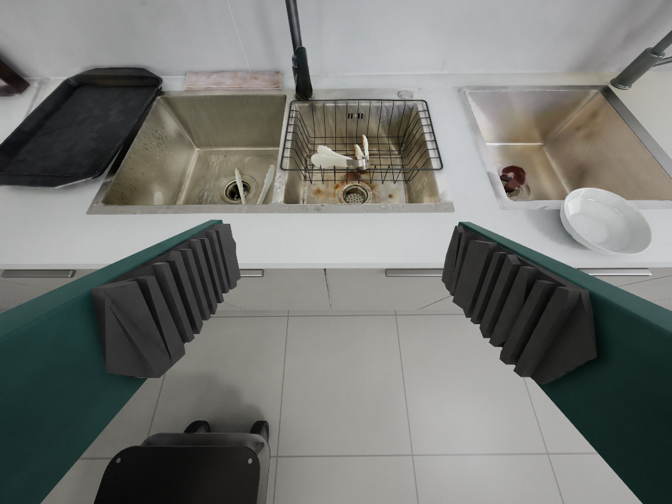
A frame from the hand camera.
So how far away from us is the black tray seen at (x=59, y=147) in this picture (cm)?
Answer:
51.3 centimetres
The pink cloth seen at (x=213, y=83) vs the white bowl seen at (x=593, y=222): how much deeper into the scene is the first (cm)?
Answer:
19.4 centimetres
At what distance from the camera does pixel (x=109, y=203) appear (cm)?
Answer:
46.7 centimetres
Give me the depth of pixel (x=290, y=330). I need it in cm.
Answer:
114.5 centimetres
Pixel (x=457, y=319) — depth (cm)?
Answer:
116.4 centimetres
In terms of distance from the camera, does pixel (x=615, y=230) exceed pixel (x=396, y=373)? Reply YES or NO.
Answer:
NO
